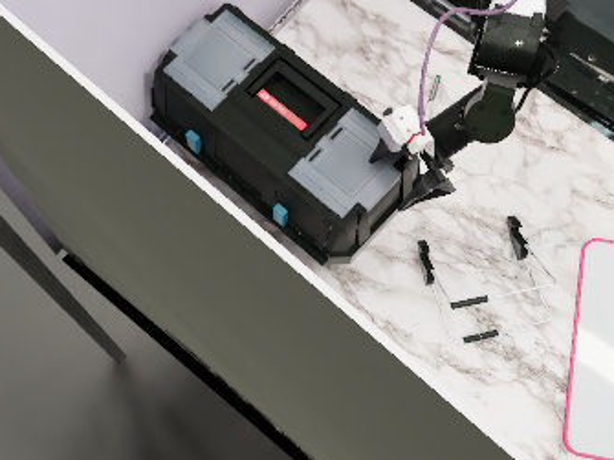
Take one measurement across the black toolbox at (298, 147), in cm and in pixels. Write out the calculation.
True size: about 42.5 cm
Opposite edges: (176, 43), (387, 223)
Size in the image = sqrt((387 - 176)^2 + (223 - 43)^2) = 277 px
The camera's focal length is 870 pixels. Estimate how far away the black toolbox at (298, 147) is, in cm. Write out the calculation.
Depth = focal length * true size / size in the image = 870 * 42.5 / 277 = 133.5 cm
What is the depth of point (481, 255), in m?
1.405
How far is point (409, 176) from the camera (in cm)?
127.2
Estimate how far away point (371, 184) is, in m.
1.239
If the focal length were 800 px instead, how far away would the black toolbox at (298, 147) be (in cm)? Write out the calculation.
Depth = focal length * true size / size in the image = 800 * 42.5 / 277 = 122.7 cm
